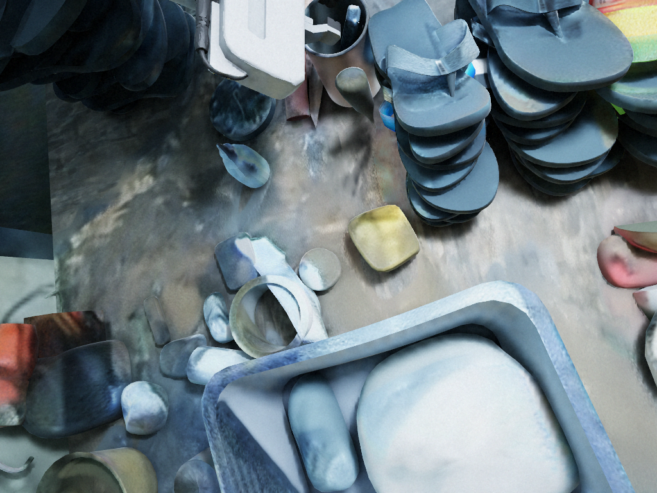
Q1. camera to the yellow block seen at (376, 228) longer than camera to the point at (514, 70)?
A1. Yes

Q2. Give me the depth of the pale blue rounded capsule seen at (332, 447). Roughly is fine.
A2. 41 cm

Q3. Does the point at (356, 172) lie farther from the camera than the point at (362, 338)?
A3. Yes

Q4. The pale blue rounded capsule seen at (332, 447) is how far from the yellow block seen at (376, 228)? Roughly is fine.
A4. 25 cm

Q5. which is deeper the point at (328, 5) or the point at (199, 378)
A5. The point at (199, 378)

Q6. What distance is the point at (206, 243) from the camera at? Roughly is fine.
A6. 54 cm

